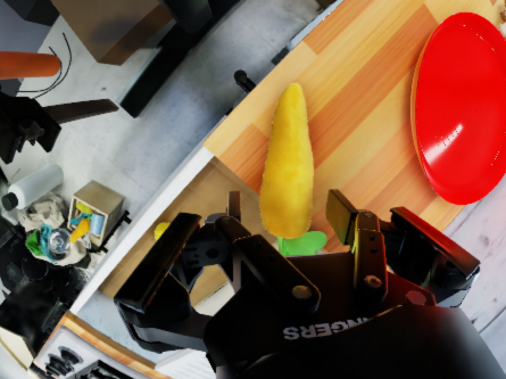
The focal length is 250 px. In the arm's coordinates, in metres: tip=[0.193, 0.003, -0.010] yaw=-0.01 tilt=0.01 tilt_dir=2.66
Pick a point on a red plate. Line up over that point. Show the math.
Red plate: at (484, 131)
Where the gripper would land: (278, 186)
Gap right in the image ~ 0.223 m
Gap up in the image ~ 0.057 m
Image right, in the arm's axes = (cos(yaw), sin(yaw)) = (cos(-0.01), sin(-0.01)) = (1.000, -0.010)
Image up, in the arm's axes = (-sin(yaw), cos(yaw)) = (0.010, 1.000)
Move = gap right * image right + gap up * image up = 0.223 * (1.000, -0.010) + 0.057 * (0.010, 1.000) = (0.224, 0.055) m
Goal = tip + move = (0.193, 0.003) + (0.224, 0.055) = (0.417, 0.058) m
Length of the move = sqrt(0.224**2 + 0.055**2) = 0.231 m
Lined up to begin with (within 0.02 m)? 0.231 >= 0.02, so no
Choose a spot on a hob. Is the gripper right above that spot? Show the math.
Hob: at (86, 365)
Where the gripper would land: (278, 186)
Gap right in the image ~ -0.292 m
Gap up in the image ~ -0.328 m
Image right, in the arm's axes = (cos(yaw), sin(yaw)) = (cos(-0.01), sin(-0.01)) = (1.000, -0.010)
Image up, in the arm's axes = (-sin(yaw), cos(yaw)) = (0.010, 1.000)
Move = gap right * image right + gap up * image up = -0.292 * (1.000, -0.010) + (-0.328) * (0.010, 1.000) = (-0.295, -0.325) m
Goal = tip + move = (0.193, 0.003) + (-0.295, -0.325) = (-0.102, -0.322) m
Length of the move = sqrt((-0.295)**2 + (-0.325)**2) = 0.439 m
Lined up (within 0.02 m)? 0.439 >= 0.02, so no
